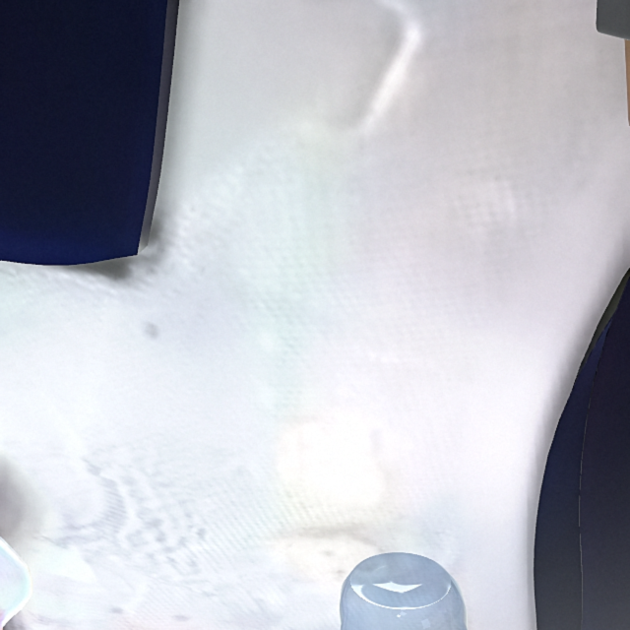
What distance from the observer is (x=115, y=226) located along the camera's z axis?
0.154 m

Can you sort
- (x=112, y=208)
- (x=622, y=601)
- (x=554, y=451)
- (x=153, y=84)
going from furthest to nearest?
(x=622, y=601), (x=554, y=451), (x=112, y=208), (x=153, y=84)

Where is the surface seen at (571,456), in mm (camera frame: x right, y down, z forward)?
(105, 58, 189)

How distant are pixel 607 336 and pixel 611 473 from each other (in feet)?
0.231

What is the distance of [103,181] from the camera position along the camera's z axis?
0.146 meters

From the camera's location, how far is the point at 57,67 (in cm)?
13.1

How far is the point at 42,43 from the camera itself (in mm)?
128

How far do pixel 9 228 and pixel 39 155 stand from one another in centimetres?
3.1

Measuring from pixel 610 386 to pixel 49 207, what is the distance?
0.207 meters

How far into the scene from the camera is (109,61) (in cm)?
12.9

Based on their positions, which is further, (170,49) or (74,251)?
(74,251)

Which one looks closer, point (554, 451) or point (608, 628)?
point (554, 451)

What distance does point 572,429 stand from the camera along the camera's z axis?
0.182 m

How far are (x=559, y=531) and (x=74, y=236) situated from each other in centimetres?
24.0

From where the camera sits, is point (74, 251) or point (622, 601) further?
point (622, 601)

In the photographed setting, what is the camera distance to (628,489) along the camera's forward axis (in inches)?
7.67

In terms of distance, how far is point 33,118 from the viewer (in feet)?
0.454

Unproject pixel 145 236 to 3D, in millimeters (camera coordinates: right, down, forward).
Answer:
(-59, -27, 160)

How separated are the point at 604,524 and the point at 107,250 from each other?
0.238 metres

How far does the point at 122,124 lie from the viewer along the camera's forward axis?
137 mm

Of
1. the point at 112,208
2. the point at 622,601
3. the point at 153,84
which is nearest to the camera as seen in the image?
the point at 153,84

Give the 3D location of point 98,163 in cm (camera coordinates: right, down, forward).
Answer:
(-6.7, -4.7, 14.4)

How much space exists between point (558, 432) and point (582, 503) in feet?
0.146
